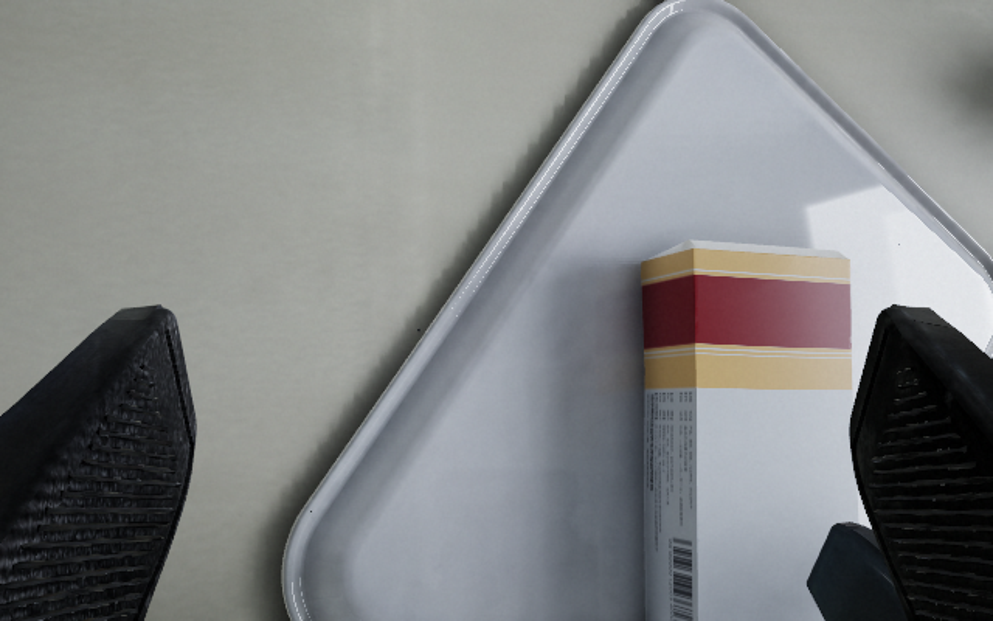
how far in front of the tool tip is the spot at pixel column 846, row 567, along the approach
6.6 cm

how much further does the gripper need to advance to be level with the spot at pixel column 419, row 107
20.8 cm

If the hand keeps moving straight where it points, how far until the fingertips are level with the spot at pixel column 761, row 84?
24.6 cm

What's the lateral misalignment of the spot at pixel column 761, row 84 relative to the jaws?
9.0 cm right

sideways move needed to align with the spot at pixel column 419, row 107?
2.8 cm left

The spot at pixel column 846, row 567, left or right of the fingertips, and how much?
8.0 cm right

